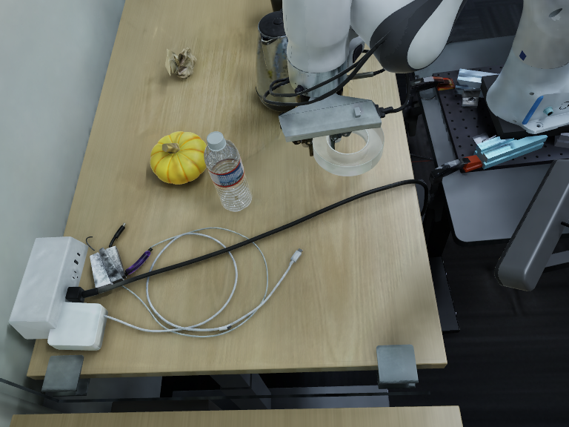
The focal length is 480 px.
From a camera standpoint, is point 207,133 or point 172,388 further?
point 172,388

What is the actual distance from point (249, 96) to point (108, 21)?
56.2 centimetres

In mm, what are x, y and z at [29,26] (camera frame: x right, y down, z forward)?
(-521, -382, 974)

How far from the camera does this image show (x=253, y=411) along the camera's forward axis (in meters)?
0.741

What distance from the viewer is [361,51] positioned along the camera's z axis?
0.723 m

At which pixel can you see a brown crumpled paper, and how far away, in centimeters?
(186, 58), 111.9 centimeters

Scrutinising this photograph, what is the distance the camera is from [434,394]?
147.3 centimetres

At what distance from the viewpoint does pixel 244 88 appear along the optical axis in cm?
111.6

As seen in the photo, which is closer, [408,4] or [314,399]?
[408,4]

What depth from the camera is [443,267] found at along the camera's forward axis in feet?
5.315

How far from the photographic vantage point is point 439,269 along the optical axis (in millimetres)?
1619

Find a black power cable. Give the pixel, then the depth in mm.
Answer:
[75, 292], 840 mm

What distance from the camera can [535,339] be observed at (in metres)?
1.524

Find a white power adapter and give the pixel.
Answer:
[81,334]

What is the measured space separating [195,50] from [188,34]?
6.9 cm

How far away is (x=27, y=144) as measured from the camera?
942 mm

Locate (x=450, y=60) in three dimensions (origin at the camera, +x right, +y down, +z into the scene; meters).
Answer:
(0.427, -0.392, 1.224)

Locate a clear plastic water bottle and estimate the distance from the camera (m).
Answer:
[238,190], 0.879 m

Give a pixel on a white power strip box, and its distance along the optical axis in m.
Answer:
(32, 322), 0.796 m

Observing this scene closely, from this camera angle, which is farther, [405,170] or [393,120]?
[393,120]

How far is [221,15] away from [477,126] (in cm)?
71.4

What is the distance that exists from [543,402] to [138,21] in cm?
160.0
